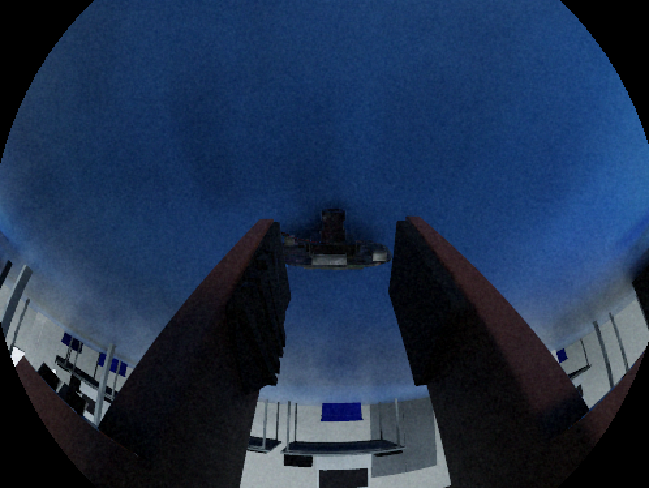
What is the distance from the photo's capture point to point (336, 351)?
0.376 meters

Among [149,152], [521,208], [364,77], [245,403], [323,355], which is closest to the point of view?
[245,403]

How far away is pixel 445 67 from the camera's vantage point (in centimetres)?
7.0

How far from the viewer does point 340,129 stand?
9.9 cm

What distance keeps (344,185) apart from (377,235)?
0.046 metres

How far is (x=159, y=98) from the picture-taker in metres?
0.078

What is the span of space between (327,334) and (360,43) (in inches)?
12.30

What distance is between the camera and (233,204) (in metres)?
0.133

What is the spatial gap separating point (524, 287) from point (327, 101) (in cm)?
32.0

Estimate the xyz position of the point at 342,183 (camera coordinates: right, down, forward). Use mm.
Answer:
(9, -33, 122)

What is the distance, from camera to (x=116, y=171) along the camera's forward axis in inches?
4.19

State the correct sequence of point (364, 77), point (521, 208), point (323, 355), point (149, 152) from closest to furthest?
point (364, 77)
point (149, 152)
point (521, 208)
point (323, 355)

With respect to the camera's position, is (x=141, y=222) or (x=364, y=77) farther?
(x=141, y=222)

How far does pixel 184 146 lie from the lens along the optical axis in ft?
0.332

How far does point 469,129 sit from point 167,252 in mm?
235

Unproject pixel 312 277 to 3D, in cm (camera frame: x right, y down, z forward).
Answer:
(-1.0, 2.8, 19.2)

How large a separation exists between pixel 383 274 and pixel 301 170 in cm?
11.4

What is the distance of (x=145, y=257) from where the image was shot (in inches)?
7.01

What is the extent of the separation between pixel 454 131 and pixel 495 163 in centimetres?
3.8

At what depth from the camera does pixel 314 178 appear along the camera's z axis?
0.120 m

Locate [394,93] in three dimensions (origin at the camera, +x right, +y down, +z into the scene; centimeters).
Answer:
(3.0, -6.6, 8.3)

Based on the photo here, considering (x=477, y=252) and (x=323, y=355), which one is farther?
(x=323, y=355)

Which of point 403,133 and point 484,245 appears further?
point 484,245
